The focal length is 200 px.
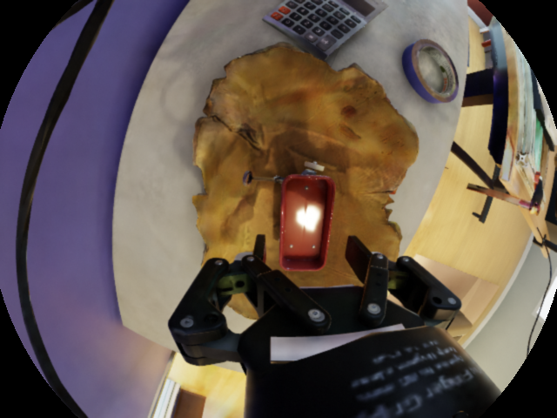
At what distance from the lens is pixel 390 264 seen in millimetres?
118

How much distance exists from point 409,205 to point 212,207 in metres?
0.259

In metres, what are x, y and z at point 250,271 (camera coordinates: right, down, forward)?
(-0.015, 0.033, 0.103)

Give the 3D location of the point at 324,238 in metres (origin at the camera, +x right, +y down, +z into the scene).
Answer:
(0.048, 0.030, 0.203)

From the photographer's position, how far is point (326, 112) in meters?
0.180

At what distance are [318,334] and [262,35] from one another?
28.2cm

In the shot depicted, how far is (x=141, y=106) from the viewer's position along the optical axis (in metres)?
0.194

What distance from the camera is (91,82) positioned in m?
0.109

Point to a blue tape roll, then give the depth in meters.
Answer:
(413, 52), 0.158 meters

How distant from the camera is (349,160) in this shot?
0.203 m

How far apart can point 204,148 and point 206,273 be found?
124 millimetres

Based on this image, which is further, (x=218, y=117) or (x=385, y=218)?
(x=385, y=218)

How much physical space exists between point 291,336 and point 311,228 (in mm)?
149

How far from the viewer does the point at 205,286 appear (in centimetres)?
8.6

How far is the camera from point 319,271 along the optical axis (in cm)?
23.9

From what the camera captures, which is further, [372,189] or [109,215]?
[109,215]

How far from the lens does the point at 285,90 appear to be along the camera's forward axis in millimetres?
176

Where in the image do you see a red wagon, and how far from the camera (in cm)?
(311, 195), 19.7 cm

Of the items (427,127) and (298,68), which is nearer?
(298,68)
